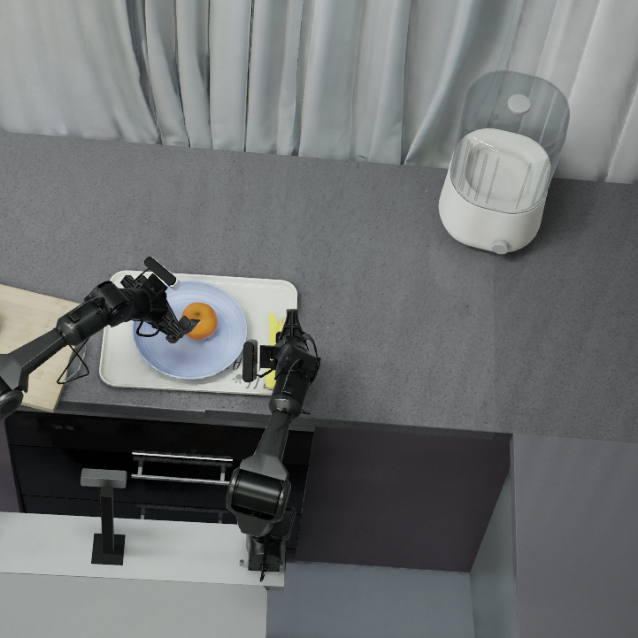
(1) Let me know the depth of the steamer at pixel x=463, y=226.
Solution: Around 3.34m
(2) closer one? pixel x=135, y=292 / pixel x=172, y=154
Solution: Pixel x=135, y=292
(3) Distance between pixel x=135, y=292 and the steamer at pixel x=463, y=226 please
Solution: Around 0.72m
(4) How far is pixel x=11, y=445 from me, looking through this camera?
Solution: Around 3.38m
